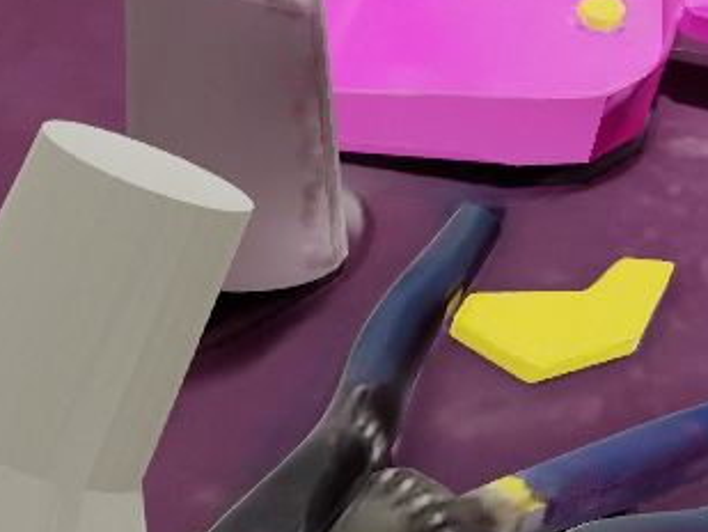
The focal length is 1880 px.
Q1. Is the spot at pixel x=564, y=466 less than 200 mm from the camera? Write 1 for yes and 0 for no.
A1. 0

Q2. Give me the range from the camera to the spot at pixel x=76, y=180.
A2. 162 mm

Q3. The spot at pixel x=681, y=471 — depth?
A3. 439 mm

